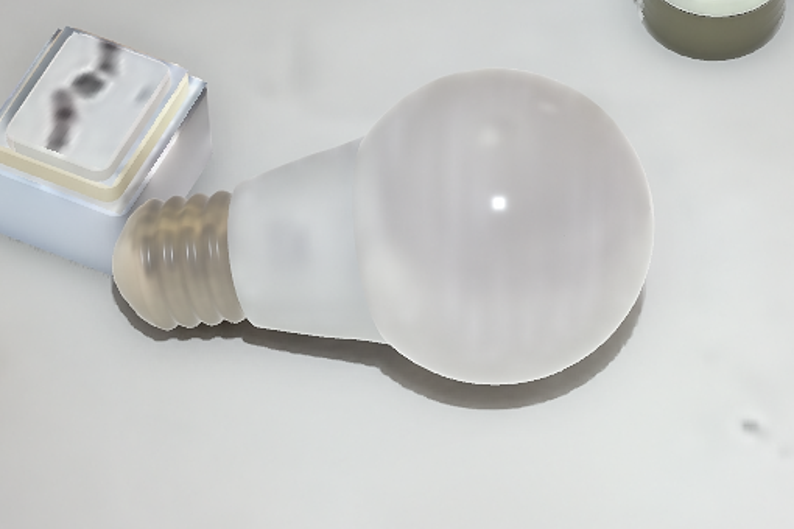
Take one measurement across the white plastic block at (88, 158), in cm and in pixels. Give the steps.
True span ≈ 4.6 cm
Endpoints: (31, 245), (156, 57)
Span in the image = √((156 - 31)² + (245 - 57)²) = 226 px
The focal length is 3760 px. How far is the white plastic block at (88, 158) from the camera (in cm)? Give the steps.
Distance = focal length · true span / span in the image = 3760 · 4.6 / 226 = 76.5 cm
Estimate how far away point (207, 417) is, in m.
0.735
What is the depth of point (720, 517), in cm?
72.1
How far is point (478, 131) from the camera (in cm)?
69.9
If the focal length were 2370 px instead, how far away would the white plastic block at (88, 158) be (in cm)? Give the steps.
Distance = focal length · true span / span in the image = 2370 · 4.6 / 226 = 48.2 cm
